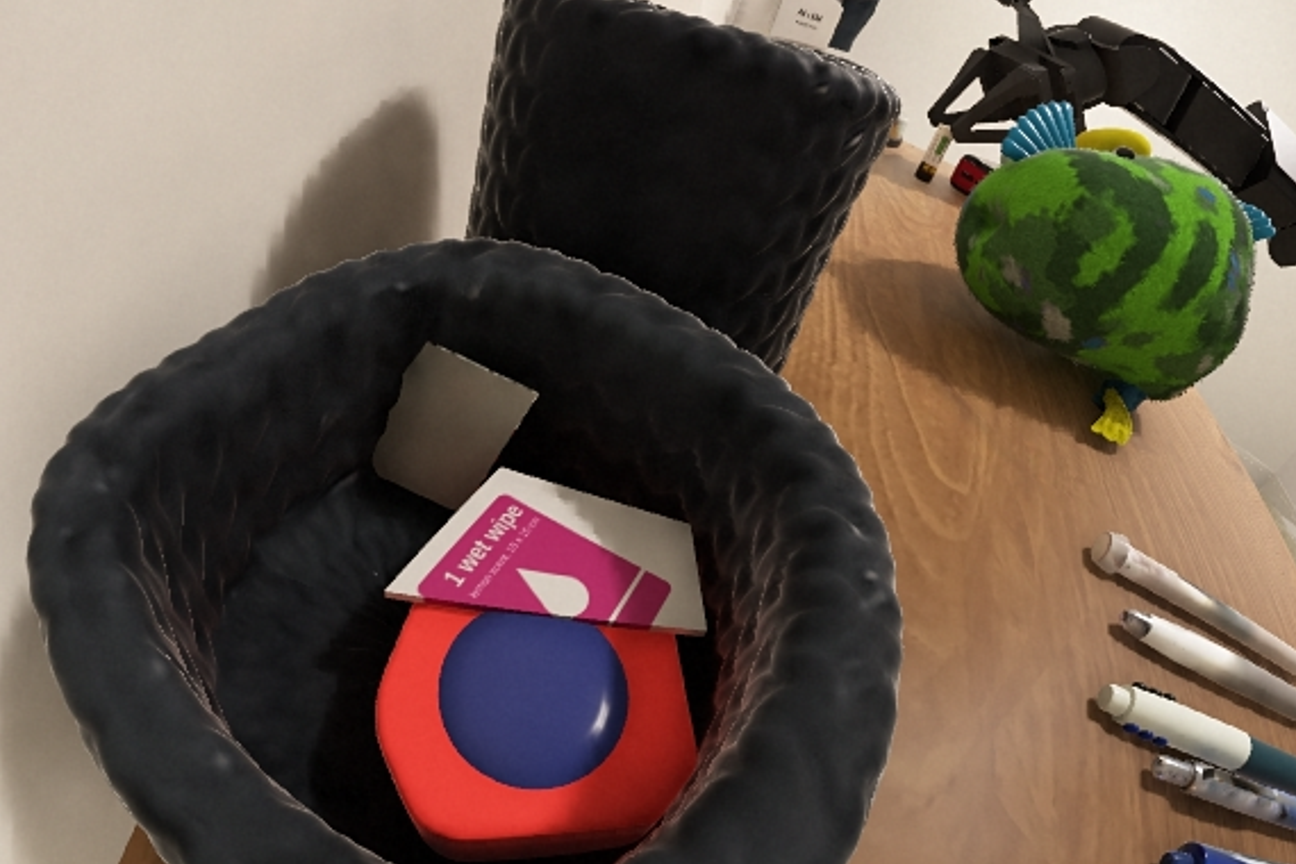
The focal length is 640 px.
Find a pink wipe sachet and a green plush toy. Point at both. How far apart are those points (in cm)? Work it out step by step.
Pink wipe sachet: pixel (617, 576), depth: about 8.5 cm
Green plush toy: pixel (1087, 289), depth: about 20.3 cm
Offset across the image: about 17.3 cm
Depth offset = 20.3 - 8.5 = 11.8 cm
Distance = sqrt(offset across the image^2 + depth offset^2) = sqrt(17.3^2 + 11.8^2) = 20.9 cm
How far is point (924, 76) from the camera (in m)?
1.854
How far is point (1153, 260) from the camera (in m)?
0.190
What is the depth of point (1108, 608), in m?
0.164
